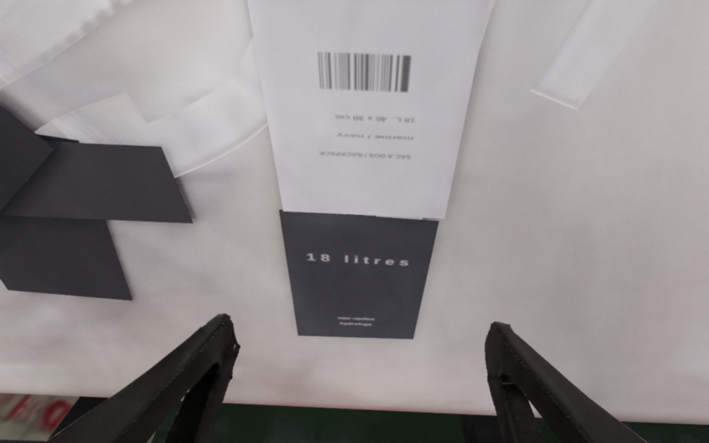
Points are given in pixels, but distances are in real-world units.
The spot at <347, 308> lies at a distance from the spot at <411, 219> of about 71 mm.
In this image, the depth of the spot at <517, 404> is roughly 85 mm.
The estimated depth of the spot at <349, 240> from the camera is 147 mm.
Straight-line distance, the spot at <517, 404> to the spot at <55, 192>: 198 mm.
